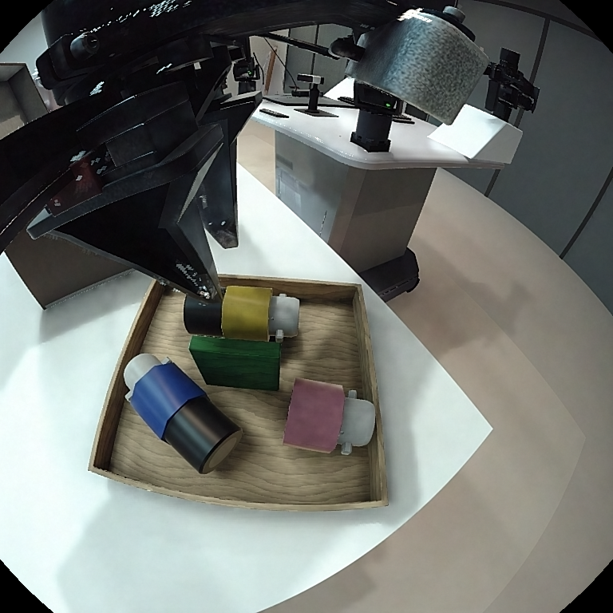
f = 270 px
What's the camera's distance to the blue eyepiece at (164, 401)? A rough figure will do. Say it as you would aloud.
ten centimetres
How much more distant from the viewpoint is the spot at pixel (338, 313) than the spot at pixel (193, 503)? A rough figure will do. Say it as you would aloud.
eight centimetres
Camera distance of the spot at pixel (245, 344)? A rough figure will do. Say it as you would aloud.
eleven centimetres
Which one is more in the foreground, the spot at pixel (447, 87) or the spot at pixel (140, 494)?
the spot at pixel (447, 87)
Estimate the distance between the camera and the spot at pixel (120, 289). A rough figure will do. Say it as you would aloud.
seventeen centimetres
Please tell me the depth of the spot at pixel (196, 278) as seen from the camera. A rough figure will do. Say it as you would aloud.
eleven centimetres
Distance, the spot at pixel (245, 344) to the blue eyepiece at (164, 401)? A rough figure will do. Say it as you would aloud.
four centimetres
